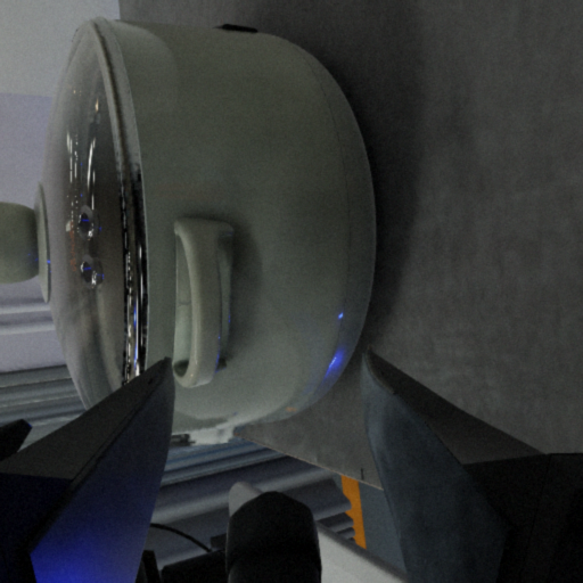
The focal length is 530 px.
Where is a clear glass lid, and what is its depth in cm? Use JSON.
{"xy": [67, 215], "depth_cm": 24.9}
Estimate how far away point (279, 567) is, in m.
0.046
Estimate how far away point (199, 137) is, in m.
0.227
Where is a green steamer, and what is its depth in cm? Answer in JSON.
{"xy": [210, 206], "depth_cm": 22.5}
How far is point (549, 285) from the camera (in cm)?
20.3
